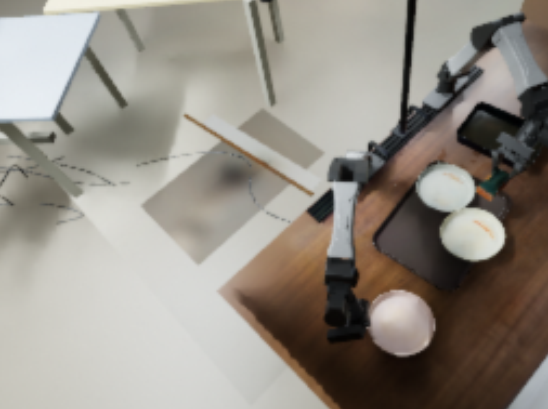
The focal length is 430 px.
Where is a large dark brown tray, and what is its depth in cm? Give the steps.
Position in the image: (419, 247)
Edge pixels: (392, 210), (469, 271)
Span in the image = sqrt((469 - 392)**2 + (271 - 210)**2) = 98 px
Actual span ~ 30.2 cm
Distance from the camera = focal length * actual span / span in the image = 430 * 30.2 / 98 = 132.5 cm
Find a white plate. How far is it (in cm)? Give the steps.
Position in the image: (408, 323)
Edge pixels: (401, 289), (401, 354)
Span in the image = 354 - 289 = 65 px
Actual span ~ 18.1 cm
Distance from the camera = focal length * actual span / span in the image = 430 * 18.1 / 65 = 119.7 cm
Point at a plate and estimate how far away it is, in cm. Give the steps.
Position in the image: (453, 182)
Edge pixels: (415, 188), (474, 188)
Span in the image = 474 - 415 = 59 px
Actual span ~ 18.9 cm
Distance from the camera = focal length * actual span / span in the image = 430 * 18.9 / 59 = 137.7 cm
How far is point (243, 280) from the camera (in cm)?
133.1
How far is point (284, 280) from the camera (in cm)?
131.7
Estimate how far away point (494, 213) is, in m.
1.352
